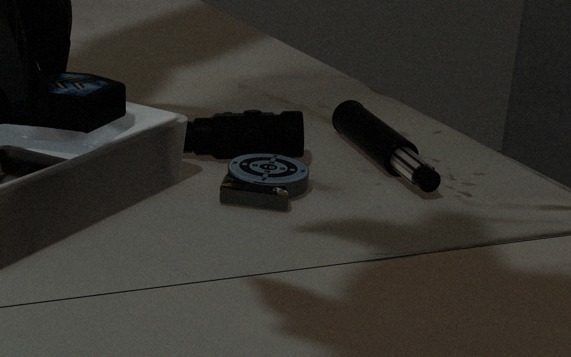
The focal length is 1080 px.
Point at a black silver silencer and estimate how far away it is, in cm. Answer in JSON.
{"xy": [380, 135], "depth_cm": 63.0}
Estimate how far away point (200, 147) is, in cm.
61.5
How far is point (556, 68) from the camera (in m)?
0.729
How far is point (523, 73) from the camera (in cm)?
75.6
